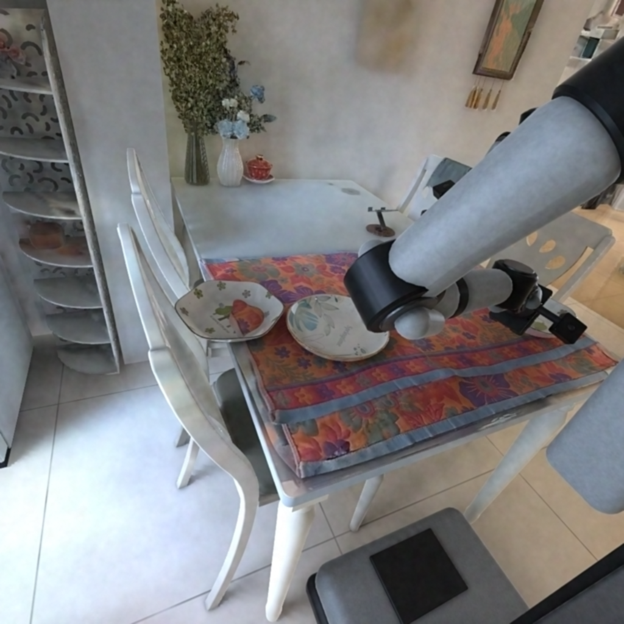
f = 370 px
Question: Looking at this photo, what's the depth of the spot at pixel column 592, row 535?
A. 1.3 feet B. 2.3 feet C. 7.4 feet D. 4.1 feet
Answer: D. 4.1 feet

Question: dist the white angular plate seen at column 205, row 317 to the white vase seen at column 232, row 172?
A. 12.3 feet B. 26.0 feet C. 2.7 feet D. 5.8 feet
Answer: C. 2.7 feet

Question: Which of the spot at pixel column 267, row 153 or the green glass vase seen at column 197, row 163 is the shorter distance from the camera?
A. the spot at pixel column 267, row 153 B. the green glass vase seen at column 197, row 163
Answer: B. the green glass vase seen at column 197, row 163

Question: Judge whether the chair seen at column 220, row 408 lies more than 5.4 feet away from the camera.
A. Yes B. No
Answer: B. No

